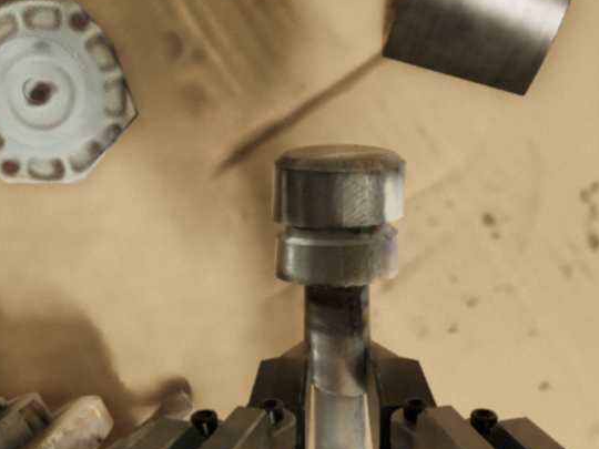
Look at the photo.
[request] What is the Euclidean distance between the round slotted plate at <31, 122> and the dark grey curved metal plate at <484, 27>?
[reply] 0.193 meters.
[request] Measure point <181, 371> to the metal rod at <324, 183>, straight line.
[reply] 0.159 meters.
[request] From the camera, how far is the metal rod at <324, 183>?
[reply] 0.144 meters.
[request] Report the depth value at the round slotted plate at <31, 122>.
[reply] 0.248 meters.
